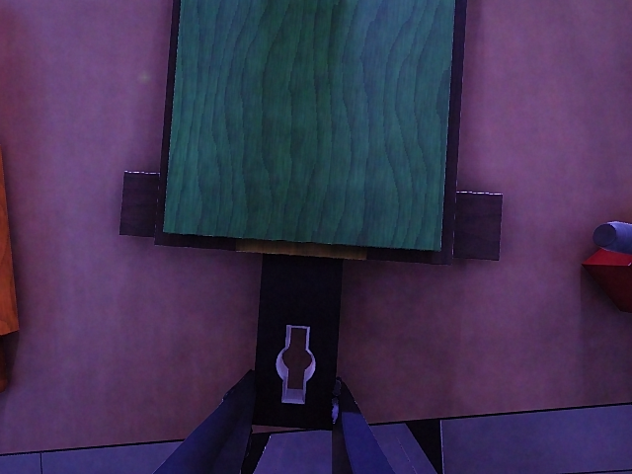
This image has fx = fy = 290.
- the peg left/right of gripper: Right
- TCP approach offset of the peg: 1.8cm
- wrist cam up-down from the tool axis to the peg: Up 5.0cm
